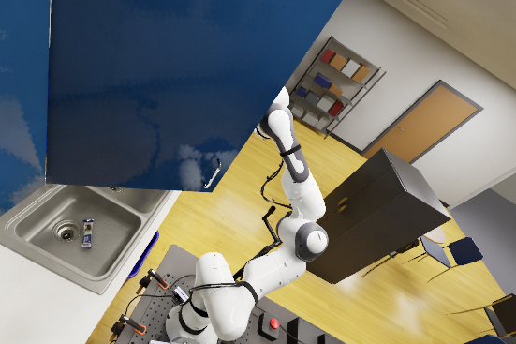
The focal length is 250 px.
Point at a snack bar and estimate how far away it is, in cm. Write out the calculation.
Location: (88, 230)
Edge pixels: (85, 248), (88, 219)
Span in the image = sqrt((88 - 85)^2 + (248 - 219)^2) = 29 px
Actual span: about 14.9 cm
Distance = focal length * actual span / span in the image = 250 * 14.9 / 29 = 128.4 cm
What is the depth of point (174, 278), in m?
1.121
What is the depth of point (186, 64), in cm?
47.7
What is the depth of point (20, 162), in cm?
47.0
